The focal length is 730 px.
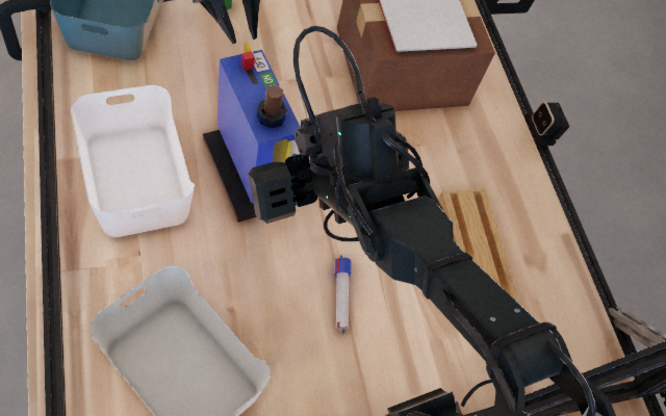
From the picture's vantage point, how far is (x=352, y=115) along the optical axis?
0.687m

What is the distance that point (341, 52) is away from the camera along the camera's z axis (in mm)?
1202

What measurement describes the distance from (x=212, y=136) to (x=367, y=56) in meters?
0.258

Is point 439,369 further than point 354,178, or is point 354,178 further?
point 439,369

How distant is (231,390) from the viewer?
888 mm

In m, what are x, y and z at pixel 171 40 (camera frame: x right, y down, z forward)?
(-0.258, -0.268, 1.159)

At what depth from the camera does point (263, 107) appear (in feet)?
2.891

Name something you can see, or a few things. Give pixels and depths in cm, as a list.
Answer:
- white bin (131, 144): 104.5 cm
- grey bin (152, 331): 91.0 cm
- brown cylinder (276, 103): 85.7 cm

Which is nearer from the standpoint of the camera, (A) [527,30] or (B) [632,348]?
(B) [632,348]

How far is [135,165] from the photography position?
40.46 inches

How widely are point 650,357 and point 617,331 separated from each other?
21.7 centimetres

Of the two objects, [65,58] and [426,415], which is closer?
[426,415]

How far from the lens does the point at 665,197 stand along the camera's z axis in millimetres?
2290

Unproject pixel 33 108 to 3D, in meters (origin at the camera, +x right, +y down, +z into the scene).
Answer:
(-0.434, -0.144, 1.053)

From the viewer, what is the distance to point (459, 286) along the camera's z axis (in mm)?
581

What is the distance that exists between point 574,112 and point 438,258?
77.52 inches

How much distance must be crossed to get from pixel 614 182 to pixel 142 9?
1.650 m

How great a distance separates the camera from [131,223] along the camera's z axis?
93.6 cm
